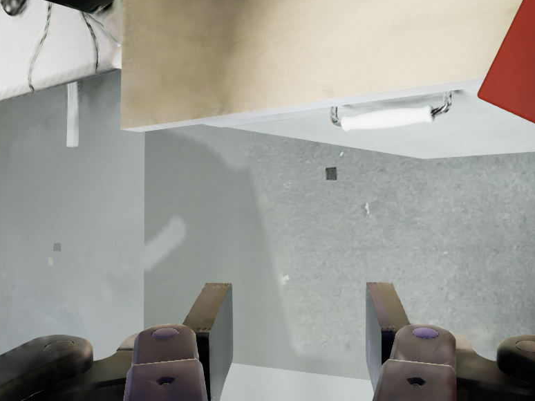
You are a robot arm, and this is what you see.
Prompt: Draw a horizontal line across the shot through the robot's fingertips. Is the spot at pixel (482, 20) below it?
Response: No.

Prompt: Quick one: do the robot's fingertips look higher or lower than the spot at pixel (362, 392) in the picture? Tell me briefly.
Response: The robot's fingertips are higher in the picture.

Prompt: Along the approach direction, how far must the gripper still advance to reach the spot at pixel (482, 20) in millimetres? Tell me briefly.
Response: 316 mm in the pointing direction.

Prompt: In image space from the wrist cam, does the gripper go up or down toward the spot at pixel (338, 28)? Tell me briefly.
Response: Looks like up.

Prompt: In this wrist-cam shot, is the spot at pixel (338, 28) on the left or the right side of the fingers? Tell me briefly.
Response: Right, that's it.

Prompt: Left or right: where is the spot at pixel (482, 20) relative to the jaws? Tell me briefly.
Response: Looks like right.

